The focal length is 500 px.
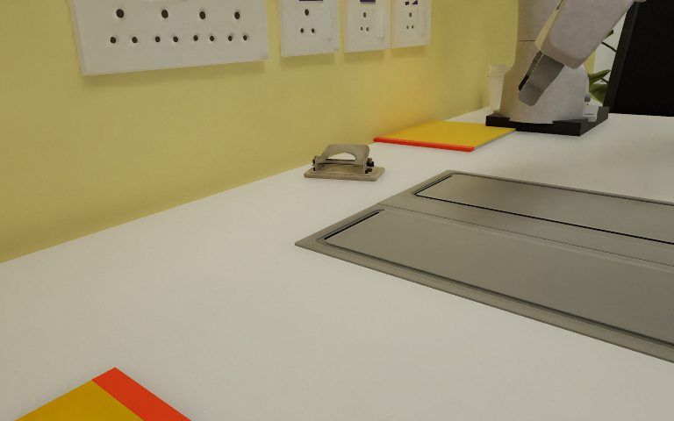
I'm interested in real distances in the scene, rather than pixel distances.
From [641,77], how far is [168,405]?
3.745ft

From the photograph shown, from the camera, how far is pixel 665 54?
1032mm

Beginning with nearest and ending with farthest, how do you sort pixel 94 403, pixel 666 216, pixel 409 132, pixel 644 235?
pixel 94 403 < pixel 644 235 < pixel 666 216 < pixel 409 132

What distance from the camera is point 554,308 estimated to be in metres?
0.345

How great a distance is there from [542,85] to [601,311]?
0.734ft

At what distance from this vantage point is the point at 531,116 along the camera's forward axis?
0.898m

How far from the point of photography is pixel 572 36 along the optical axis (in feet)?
1.321

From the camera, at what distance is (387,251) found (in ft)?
1.461

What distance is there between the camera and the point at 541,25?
2.811 ft

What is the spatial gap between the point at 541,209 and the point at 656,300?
192 millimetres

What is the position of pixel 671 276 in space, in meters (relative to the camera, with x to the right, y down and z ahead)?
(0.254, 0.050, 0.380)

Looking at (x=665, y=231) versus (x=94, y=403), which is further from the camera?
(x=665, y=231)

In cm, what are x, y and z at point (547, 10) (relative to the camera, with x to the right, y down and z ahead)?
(35.4, -33.8, 84.5)

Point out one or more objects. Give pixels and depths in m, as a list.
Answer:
- yellow notepad (483, 137): 0.869 m
- hole punch (355, 171): 0.682 m
- grey rectangular panel (542, 201): 0.554 m

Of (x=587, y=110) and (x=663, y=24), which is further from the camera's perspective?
(x=663, y=24)

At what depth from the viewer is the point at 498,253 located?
0.432 m

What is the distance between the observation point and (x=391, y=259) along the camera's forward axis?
0.429 m
